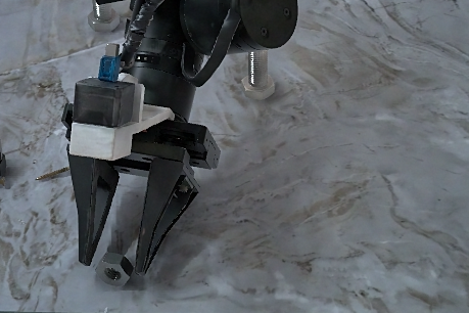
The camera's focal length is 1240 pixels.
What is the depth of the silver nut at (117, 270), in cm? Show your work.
Real size ≈ 2.3 cm
Opposite edges: (99, 261), (129, 277)
Apparent size = √((129 - 99)² + (277 - 261)²) = 34 px
Depth = focal length × real size / apparent size = 1240 × 2.3 / 34 = 83.9 cm
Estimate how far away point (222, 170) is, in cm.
93.2
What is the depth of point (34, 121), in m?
0.977
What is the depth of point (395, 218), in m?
0.892
